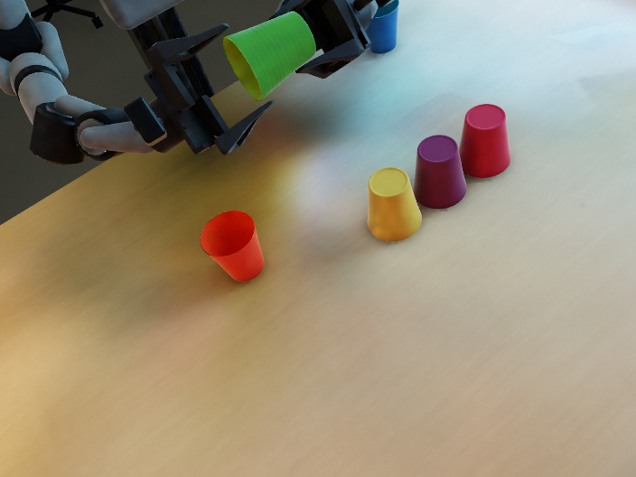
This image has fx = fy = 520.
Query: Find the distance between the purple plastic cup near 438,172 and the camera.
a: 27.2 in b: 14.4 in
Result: a
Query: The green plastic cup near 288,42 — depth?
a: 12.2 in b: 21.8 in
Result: b
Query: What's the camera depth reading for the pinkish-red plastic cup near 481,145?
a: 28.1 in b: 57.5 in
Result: a
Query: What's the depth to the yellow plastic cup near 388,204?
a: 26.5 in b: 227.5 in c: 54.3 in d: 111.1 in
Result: a
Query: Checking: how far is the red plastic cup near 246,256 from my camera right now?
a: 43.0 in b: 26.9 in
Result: b
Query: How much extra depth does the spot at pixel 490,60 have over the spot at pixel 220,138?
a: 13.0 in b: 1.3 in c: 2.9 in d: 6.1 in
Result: a
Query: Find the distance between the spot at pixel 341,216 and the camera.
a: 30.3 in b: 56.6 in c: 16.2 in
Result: a
